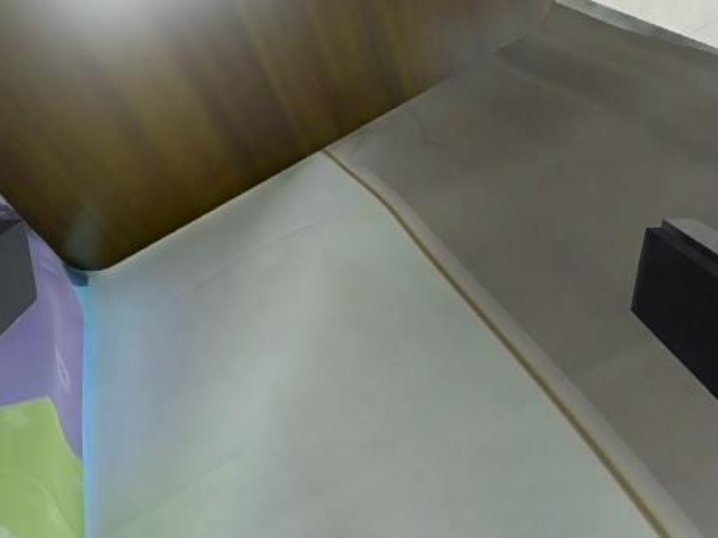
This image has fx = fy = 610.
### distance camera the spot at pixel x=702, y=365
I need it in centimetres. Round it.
7 centimetres

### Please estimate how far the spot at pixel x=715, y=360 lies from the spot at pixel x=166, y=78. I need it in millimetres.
594 millimetres

